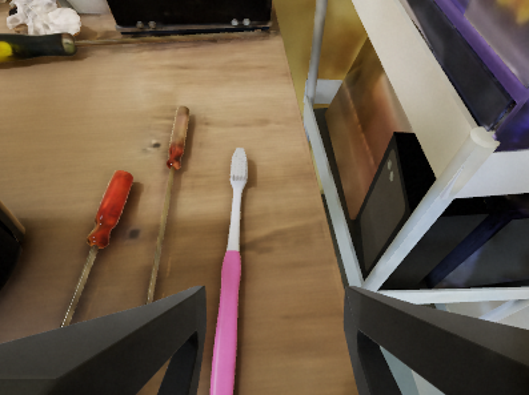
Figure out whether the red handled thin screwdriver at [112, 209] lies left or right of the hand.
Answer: left
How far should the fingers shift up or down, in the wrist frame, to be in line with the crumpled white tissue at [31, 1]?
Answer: up: 167 mm
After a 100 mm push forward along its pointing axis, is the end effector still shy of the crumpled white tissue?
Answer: yep
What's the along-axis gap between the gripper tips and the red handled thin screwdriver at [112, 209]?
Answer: 127 mm
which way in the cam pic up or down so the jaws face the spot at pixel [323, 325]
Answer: down
